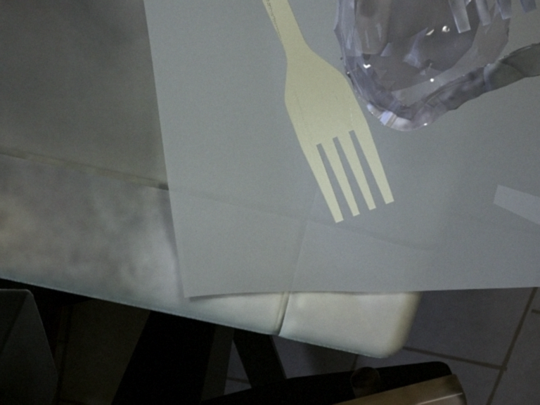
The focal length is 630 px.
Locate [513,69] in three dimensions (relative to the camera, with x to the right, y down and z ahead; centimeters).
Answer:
(7.5, -4.1, 19.1)

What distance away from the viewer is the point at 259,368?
1194 mm

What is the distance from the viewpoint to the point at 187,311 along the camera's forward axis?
252mm

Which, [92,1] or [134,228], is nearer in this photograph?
[92,1]

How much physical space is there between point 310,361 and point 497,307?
0.402 meters

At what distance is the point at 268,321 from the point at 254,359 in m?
0.970

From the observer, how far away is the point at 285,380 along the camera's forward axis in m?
0.615

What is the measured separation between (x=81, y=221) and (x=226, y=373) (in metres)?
0.541

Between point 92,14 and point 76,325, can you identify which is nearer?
point 92,14

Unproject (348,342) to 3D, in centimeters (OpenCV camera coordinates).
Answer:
(3.2, 5.7, 25.4)

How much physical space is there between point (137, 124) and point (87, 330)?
117.9 centimetres

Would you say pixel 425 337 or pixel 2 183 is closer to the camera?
pixel 2 183

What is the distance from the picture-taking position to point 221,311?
251mm

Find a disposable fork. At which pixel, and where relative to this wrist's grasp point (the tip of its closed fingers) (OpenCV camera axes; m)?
(327,118), offset (0.015, -0.043, 0.121)

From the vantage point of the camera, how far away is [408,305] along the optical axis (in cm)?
24.8

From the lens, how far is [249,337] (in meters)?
1.173

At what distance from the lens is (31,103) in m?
0.231

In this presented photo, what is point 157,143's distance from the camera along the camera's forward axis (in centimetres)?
23.5
